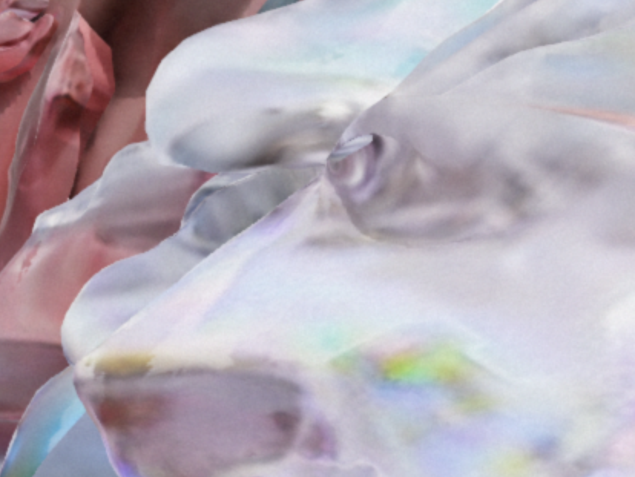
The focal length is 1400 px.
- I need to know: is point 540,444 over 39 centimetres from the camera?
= No
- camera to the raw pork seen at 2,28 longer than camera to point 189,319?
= Yes
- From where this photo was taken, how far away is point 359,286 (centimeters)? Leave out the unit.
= 34.4
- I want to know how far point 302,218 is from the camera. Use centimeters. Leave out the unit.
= 36.0
